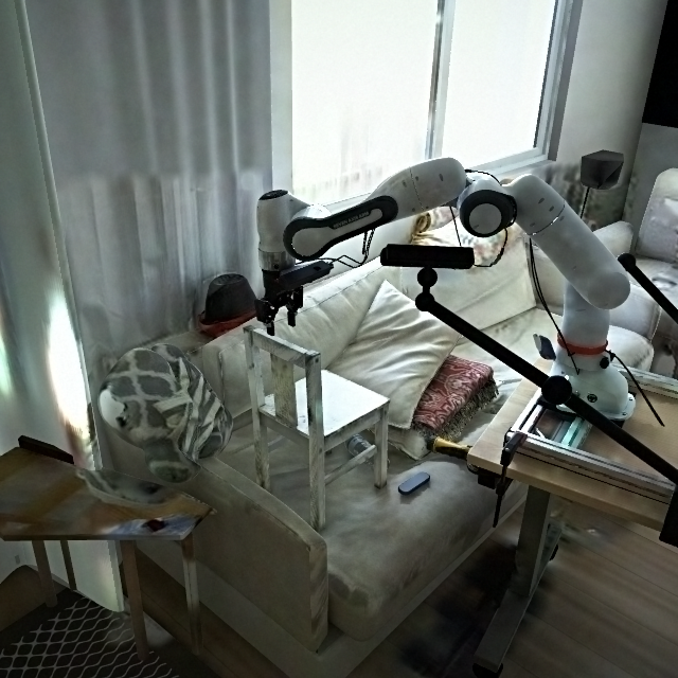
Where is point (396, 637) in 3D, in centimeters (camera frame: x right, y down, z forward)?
(17.1, 88.3, 214.7)

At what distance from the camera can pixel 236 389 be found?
2158 millimetres

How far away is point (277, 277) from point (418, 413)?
0.802 metres

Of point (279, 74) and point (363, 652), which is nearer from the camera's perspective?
point (363, 652)

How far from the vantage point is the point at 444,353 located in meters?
2.495

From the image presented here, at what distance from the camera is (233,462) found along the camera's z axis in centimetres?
227.1

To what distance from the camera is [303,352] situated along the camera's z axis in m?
1.780

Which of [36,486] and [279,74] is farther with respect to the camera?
[279,74]

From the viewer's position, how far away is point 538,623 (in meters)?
2.204

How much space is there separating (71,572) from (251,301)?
0.999 m

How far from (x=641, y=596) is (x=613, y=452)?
0.853 m

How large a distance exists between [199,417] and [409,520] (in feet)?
2.061

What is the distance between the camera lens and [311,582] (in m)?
1.709

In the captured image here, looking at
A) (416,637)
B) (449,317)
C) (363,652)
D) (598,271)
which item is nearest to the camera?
(449,317)

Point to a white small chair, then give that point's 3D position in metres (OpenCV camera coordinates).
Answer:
(333, 412), at (-0.016, 0.201, 1.978)

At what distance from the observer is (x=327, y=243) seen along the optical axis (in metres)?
1.598

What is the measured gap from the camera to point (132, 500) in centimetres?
183.2

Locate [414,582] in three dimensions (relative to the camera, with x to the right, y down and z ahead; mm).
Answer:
(200, 643, 1918)

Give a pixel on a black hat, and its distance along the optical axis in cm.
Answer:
(224, 296), 223.0 cm
